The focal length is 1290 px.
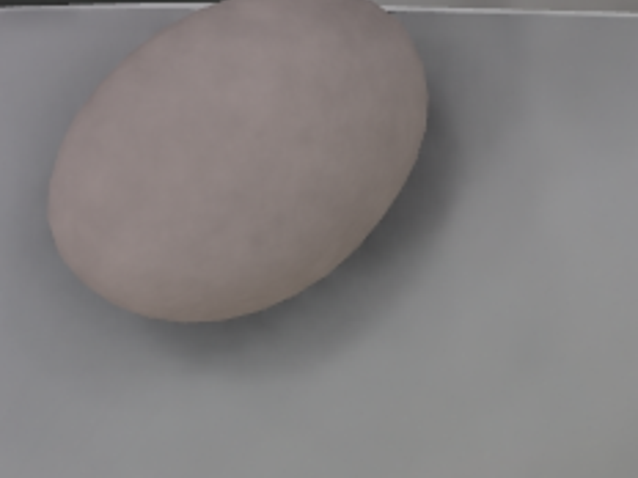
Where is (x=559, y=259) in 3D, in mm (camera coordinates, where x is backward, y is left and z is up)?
(-217, -41, -3)

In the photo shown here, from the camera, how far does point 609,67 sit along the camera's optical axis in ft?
0.721

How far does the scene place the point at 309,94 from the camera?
0.184 meters

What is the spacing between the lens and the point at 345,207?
190 mm

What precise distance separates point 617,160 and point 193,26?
76 mm

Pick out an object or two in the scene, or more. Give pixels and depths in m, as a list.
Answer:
- beige makeup sponge (224, 146): 0.182 m

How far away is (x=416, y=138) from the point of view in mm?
197

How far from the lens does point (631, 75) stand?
22.0cm

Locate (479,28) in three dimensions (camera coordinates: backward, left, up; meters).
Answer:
(-0.221, -0.027, 0.036)

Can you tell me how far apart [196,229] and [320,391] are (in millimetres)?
45

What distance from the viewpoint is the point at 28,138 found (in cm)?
22.0

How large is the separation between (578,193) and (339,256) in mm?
47

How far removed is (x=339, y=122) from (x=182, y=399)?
59 millimetres

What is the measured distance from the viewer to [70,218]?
0.619 feet

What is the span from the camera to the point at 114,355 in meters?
0.217
